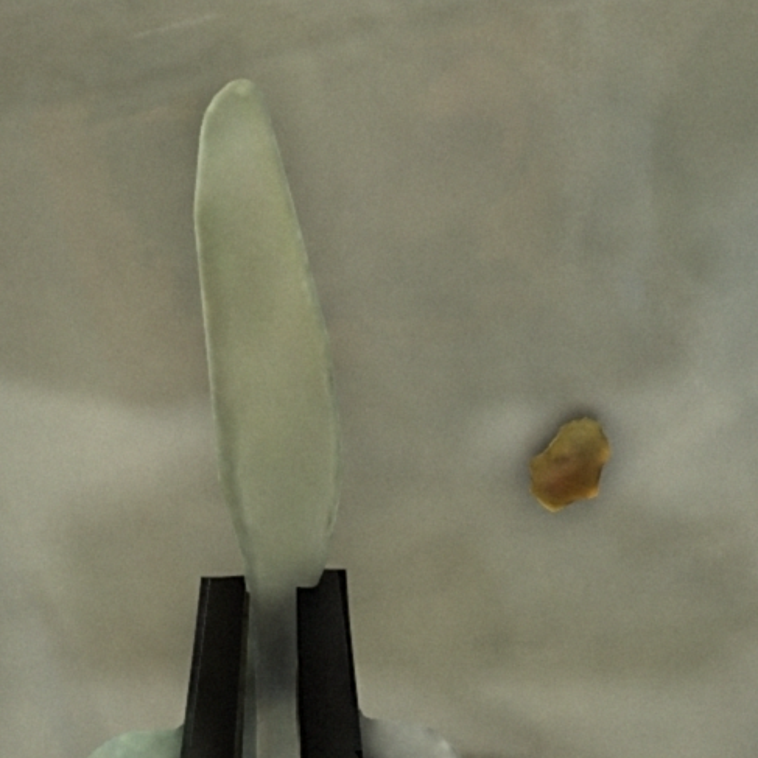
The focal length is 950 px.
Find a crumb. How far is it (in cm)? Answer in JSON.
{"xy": [576, 470], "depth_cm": 18.8}
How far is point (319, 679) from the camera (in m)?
0.118
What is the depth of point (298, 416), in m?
0.121
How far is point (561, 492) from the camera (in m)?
0.190
